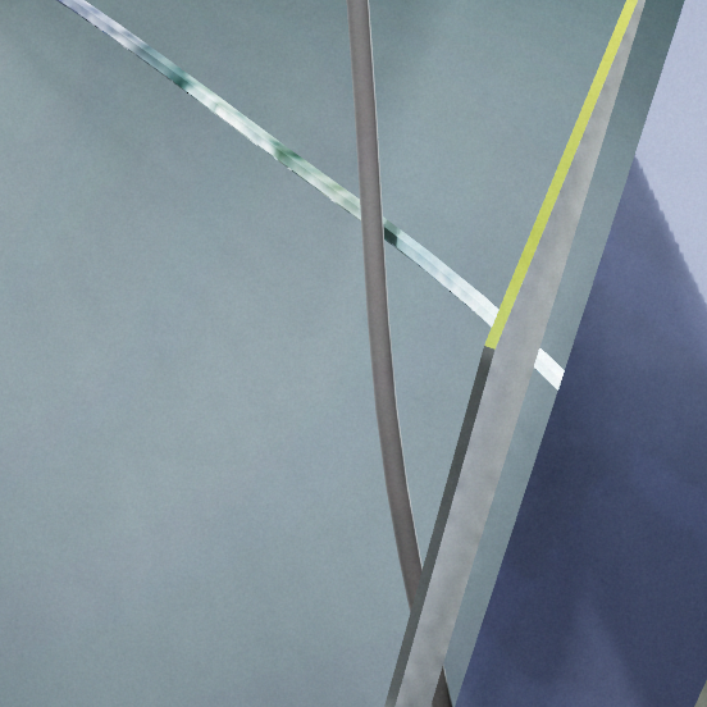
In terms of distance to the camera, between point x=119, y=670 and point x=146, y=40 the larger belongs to point x=146, y=40.
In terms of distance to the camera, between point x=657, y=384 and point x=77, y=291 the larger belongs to point x=77, y=291.
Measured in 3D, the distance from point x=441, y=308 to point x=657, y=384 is 0.272 meters.
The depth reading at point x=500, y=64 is 0.748 meters.
